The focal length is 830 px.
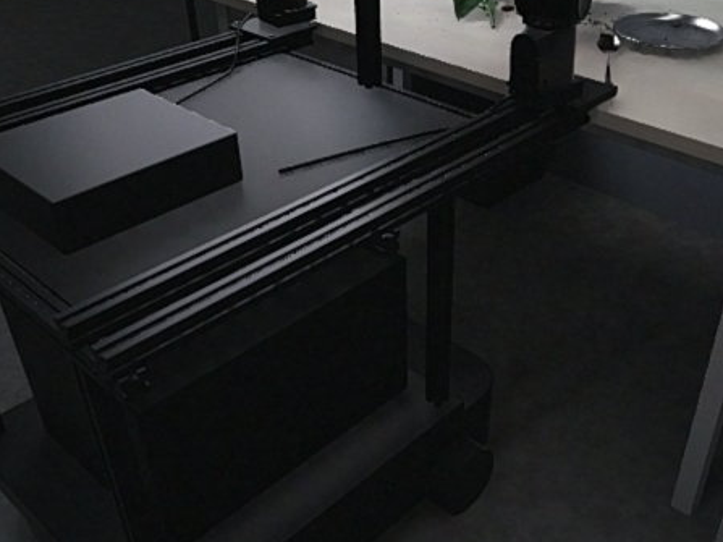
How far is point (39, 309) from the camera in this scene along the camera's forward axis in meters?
0.908

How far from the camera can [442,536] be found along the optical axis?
151.0 cm

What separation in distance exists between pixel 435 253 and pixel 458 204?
1296 mm

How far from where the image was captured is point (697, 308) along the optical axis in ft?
6.765

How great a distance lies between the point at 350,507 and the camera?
4.288 feet

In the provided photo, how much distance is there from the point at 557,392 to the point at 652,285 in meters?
0.524

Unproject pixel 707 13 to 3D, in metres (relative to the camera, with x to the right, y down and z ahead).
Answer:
(0.692, -0.514, 1.633)

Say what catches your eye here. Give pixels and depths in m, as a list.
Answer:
- silver metal plate (697, 29): 1.540 m

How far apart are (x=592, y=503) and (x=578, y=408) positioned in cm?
26.8

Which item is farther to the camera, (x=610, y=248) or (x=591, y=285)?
(x=610, y=248)

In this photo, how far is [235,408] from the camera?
3.861ft

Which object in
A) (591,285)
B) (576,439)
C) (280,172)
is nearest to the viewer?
(280,172)

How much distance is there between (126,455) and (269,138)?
51.3 centimetres

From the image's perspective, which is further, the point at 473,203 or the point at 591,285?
the point at 473,203

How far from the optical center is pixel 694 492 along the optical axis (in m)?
1.482

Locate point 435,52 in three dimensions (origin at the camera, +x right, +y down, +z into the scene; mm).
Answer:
(133, -388, 1480)

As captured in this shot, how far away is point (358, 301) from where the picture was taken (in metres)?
1.286

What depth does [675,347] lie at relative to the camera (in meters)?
1.937
